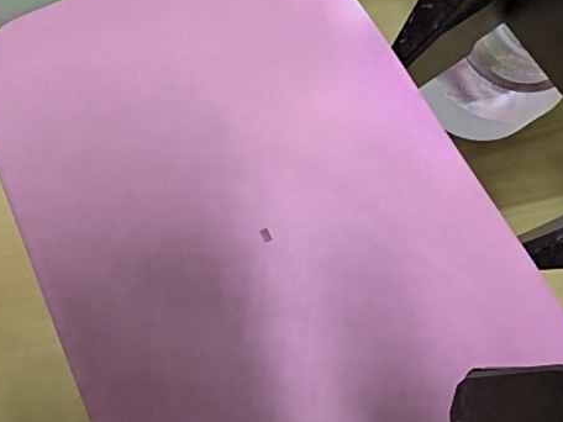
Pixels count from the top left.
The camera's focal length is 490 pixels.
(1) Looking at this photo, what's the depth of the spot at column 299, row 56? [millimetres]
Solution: 148 millimetres
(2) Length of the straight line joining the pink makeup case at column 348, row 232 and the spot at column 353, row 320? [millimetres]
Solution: 23 millimetres
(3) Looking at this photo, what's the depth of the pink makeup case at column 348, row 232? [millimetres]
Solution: 134 millimetres
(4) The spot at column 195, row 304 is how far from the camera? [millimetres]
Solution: 123 millimetres
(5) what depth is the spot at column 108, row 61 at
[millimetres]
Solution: 139 millimetres
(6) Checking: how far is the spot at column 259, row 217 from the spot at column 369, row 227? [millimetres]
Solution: 29 millimetres
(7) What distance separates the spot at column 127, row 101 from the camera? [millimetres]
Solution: 136 millimetres
